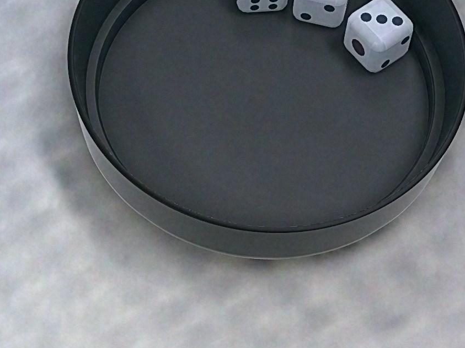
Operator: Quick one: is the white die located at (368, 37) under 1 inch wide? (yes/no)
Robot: yes
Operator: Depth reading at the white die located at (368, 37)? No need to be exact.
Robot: That's 13 inches.
